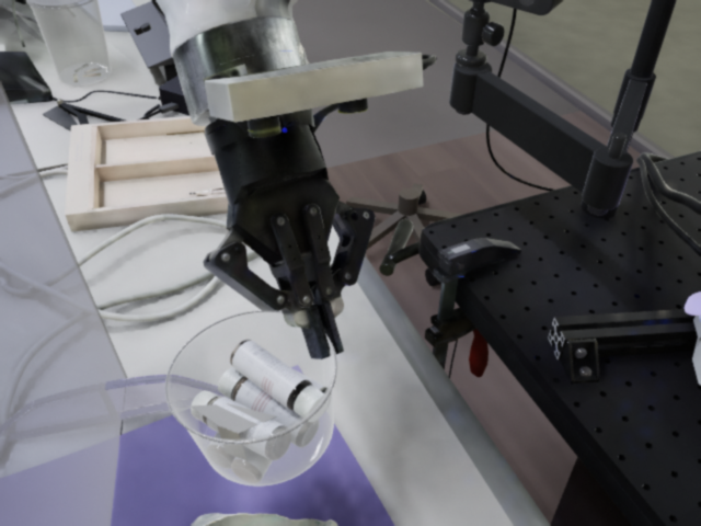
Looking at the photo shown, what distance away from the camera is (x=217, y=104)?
38.2 cm

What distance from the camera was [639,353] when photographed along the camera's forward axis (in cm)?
66.0

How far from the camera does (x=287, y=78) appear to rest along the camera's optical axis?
1.251 ft

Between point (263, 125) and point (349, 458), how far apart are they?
1.091 ft

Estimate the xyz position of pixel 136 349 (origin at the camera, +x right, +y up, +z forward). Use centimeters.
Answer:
(-22.0, -8.8, 69.9)

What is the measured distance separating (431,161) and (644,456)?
1.830m

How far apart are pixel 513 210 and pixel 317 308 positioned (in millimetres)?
431

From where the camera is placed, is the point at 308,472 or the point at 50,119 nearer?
the point at 308,472

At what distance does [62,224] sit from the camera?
856 millimetres

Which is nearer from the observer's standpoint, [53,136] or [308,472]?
[308,472]

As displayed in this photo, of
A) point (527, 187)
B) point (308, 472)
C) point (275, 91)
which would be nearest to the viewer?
point (275, 91)

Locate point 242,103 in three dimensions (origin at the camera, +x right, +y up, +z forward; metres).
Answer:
(-0.059, 0.086, 0.369)

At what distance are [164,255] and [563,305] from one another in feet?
1.505

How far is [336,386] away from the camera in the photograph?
2.188 feet

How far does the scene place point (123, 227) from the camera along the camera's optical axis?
33.58 inches

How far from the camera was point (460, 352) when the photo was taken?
166.9 centimetres

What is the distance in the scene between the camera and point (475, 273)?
747 millimetres

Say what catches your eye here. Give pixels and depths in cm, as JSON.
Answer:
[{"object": "clear container", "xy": [68, 45], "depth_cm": 109.0}, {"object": "small bottle", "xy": [275, 385], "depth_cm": 46.6}]
